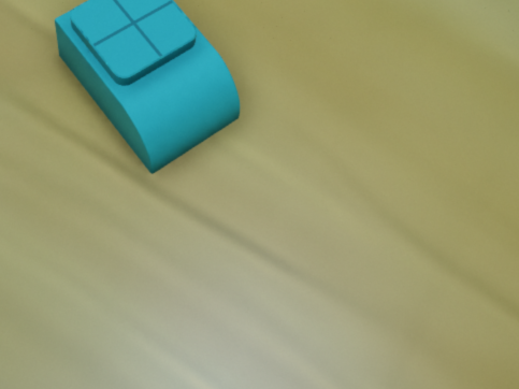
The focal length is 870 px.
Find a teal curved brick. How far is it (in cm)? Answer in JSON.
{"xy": [128, 54], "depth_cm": 23.3}
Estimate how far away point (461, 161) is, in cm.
25.9
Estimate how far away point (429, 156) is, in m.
0.258
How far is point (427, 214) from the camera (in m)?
0.250
